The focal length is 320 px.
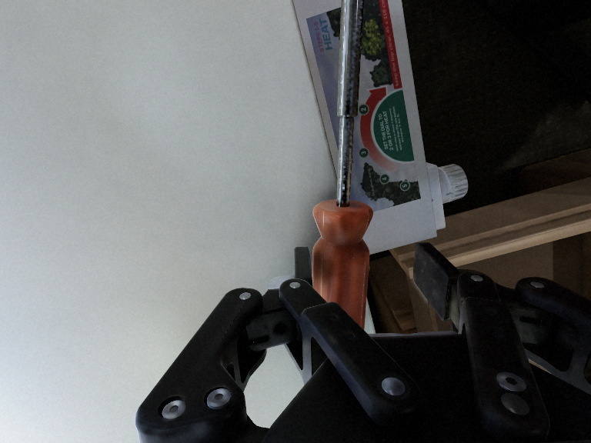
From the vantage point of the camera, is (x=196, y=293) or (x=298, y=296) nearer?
(x=298, y=296)

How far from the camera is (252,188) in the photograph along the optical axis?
0.175 meters

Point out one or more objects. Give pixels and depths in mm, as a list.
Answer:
- screwdriver (340, 268): 159 mm

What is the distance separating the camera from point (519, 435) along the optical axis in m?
0.060

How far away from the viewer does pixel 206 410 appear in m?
0.071

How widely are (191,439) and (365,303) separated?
12.3 cm

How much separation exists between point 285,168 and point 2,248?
16.7 centimetres

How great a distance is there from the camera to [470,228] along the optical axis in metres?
0.529

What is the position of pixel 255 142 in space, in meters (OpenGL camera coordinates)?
(-0.021, 0.041, -0.167)

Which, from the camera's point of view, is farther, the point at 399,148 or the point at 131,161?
the point at 399,148

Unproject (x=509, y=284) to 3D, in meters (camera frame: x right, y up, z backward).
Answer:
(0.408, -0.121, -0.617)

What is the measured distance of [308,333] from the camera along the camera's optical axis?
97 mm

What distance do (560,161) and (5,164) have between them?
1.085m

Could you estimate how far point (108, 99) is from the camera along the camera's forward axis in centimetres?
15.9

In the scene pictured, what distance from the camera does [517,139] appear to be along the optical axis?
943 mm

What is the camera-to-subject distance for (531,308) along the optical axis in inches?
4.44

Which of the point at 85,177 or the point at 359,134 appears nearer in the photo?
the point at 85,177

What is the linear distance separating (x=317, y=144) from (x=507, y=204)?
54.3cm
